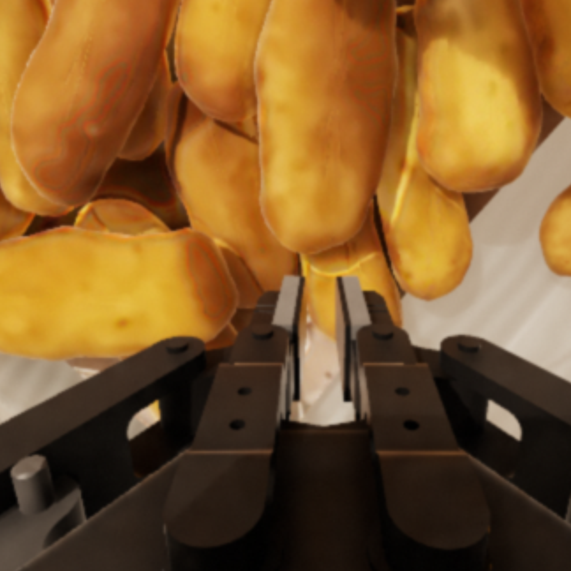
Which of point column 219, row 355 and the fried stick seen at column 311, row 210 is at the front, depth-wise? Point column 219, row 355
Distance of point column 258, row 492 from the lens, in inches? 2.5 inches
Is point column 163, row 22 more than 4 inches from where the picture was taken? Yes
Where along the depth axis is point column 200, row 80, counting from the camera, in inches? 6.6 inches
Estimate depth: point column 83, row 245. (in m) 0.180 meters
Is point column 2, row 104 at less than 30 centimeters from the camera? Yes
